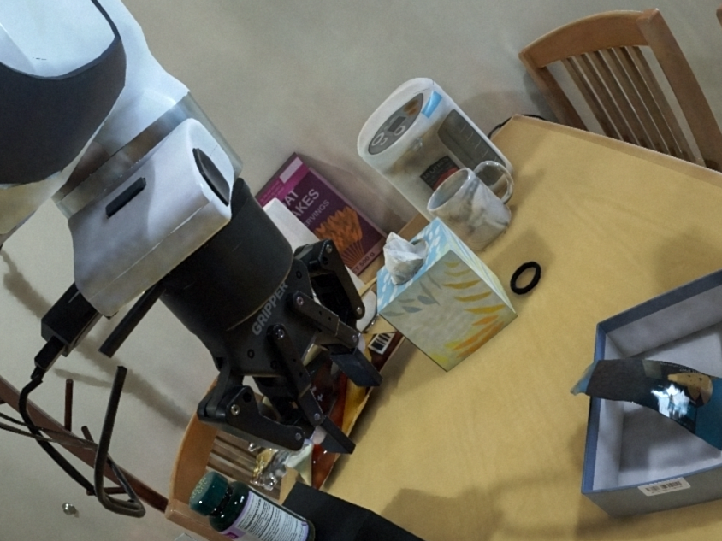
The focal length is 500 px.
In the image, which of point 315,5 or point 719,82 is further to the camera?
point 719,82

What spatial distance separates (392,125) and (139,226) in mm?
686

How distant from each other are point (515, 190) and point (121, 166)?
0.75 metres

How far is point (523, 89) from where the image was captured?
109.3 cm

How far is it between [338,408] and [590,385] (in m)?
0.43

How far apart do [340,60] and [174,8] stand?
0.41 m

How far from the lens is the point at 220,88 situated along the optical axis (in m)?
1.06

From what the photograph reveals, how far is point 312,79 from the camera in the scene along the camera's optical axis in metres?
1.07

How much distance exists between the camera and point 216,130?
0.750 feet

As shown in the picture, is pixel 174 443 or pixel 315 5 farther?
pixel 174 443

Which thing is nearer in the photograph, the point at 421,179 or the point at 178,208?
the point at 178,208

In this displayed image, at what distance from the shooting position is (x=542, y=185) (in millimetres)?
760

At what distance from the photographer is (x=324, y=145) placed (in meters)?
1.13

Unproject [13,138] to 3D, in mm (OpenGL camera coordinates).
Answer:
(-91, 35, -106)

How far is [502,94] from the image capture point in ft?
3.60

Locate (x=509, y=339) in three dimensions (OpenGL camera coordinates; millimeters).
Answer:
(178, -83, -576)

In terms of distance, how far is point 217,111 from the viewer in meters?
1.08
